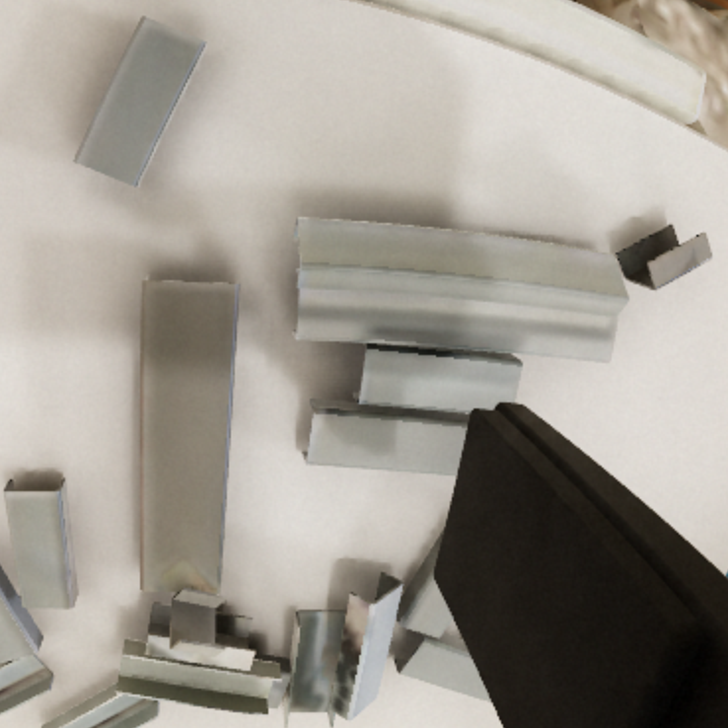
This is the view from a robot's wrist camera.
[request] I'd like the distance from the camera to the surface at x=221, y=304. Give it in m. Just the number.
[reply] 0.091
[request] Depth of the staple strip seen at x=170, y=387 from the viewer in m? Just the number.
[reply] 0.093
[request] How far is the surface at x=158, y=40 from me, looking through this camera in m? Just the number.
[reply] 0.081
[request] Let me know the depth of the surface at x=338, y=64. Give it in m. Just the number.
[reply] 0.092
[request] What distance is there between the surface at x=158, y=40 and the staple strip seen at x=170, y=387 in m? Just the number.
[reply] 0.048
